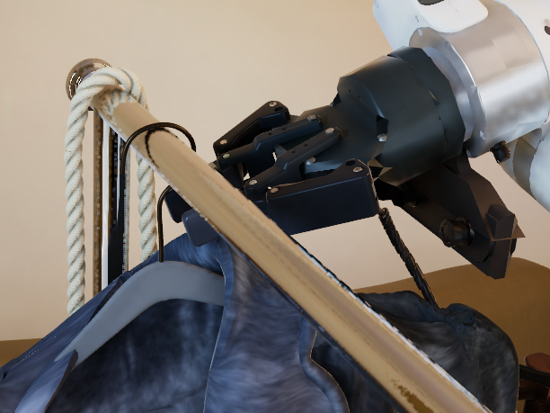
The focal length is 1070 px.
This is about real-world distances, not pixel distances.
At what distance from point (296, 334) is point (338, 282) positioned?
21.4 centimetres

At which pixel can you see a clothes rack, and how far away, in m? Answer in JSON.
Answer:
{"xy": [255, 235], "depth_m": 0.482}

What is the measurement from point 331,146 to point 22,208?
1.55 m

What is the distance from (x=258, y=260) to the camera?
0.47 metres

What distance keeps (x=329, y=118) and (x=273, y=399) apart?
0.17 meters

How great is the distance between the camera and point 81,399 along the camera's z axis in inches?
26.85

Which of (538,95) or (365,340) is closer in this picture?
(365,340)

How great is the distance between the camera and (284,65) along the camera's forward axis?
7.364ft

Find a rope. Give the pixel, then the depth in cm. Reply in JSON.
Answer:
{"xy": [71, 193], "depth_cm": 67.9}

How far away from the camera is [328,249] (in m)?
2.49

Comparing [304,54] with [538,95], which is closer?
[538,95]

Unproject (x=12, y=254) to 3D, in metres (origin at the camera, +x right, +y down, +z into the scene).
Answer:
(-0.521, 0.094, 2.113)

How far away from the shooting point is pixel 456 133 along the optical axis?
2.085ft

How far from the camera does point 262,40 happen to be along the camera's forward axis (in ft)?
7.21

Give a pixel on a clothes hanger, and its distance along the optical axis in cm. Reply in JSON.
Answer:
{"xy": [132, 297], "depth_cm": 63.4}

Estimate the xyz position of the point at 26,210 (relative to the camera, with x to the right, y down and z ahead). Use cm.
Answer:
(-48.7, 0.9, 209.3)

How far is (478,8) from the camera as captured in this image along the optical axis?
2.109ft

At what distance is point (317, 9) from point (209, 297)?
165.5 centimetres

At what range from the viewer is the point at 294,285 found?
0.45 meters
